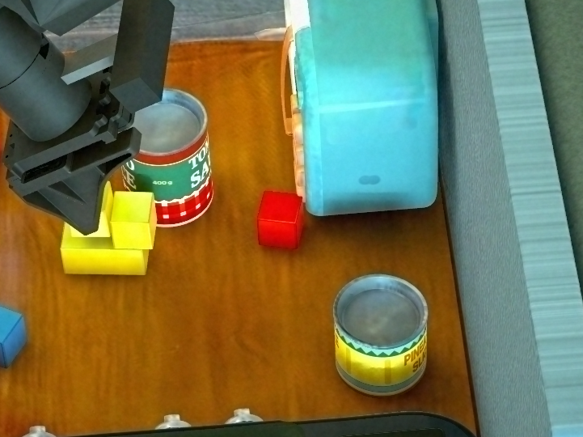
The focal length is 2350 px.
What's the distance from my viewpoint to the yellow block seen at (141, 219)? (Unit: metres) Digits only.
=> 1.69
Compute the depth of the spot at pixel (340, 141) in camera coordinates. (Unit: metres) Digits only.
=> 1.67
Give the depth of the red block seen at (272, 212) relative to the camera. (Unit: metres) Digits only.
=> 1.72
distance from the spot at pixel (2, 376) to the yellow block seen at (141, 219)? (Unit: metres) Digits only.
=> 0.15
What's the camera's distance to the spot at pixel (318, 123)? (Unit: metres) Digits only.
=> 1.66
